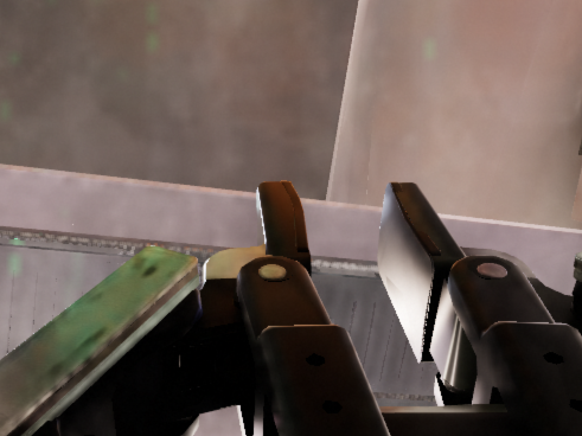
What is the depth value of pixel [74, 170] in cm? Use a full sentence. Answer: The distance between the lens and pixel [74, 170] is 49.3 cm.
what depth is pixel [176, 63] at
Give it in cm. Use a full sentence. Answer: Pixel [176, 63] appears at a camera distance of 49.5 cm.
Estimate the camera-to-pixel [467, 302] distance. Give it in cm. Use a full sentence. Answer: The distance between the lens and pixel [467, 302] is 12.3 cm.
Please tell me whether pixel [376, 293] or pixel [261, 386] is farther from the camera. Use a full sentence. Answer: Between pixel [261, 386] and pixel [376, 293], the one that lies farther from the camera is pixel [376, 293].
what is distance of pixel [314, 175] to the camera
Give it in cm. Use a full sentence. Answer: Looking through the camera, pixel [314, 175] is about 53.1 cm away.
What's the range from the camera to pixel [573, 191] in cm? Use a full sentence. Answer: Along the camera's viewing axis, pixel [573, 191] is 27.3 cm out.
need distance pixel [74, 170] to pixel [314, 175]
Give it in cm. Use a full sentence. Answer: The distance of pixel [74, 170] from pixel [314, 175] is about 15.9 cm.
